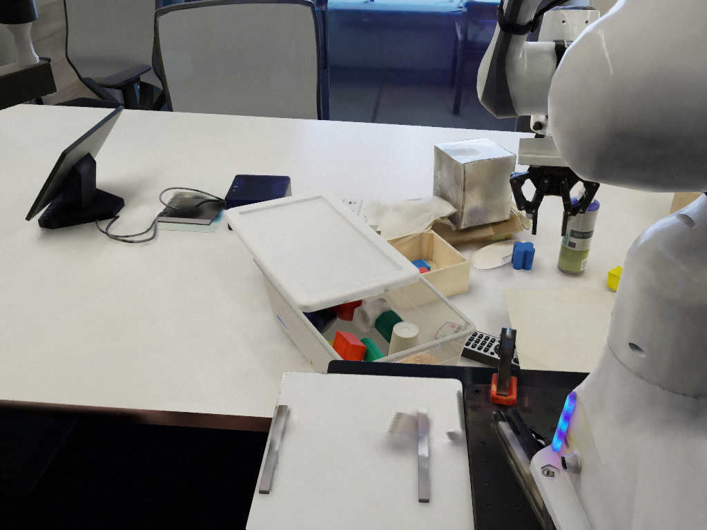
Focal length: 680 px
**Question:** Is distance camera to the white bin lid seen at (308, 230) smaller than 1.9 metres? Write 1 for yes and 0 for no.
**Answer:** 1

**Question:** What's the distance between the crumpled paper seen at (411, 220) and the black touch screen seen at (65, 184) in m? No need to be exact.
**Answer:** 0.7

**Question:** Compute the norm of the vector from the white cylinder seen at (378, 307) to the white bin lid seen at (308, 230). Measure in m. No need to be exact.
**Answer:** 0.2

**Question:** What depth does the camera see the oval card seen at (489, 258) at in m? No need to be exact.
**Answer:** 1.3

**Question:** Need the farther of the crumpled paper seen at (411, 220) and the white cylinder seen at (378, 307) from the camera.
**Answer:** crumpled paper

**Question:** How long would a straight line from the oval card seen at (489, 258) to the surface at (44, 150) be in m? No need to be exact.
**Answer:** 1.2

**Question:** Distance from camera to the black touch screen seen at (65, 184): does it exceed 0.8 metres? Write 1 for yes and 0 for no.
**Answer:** 1

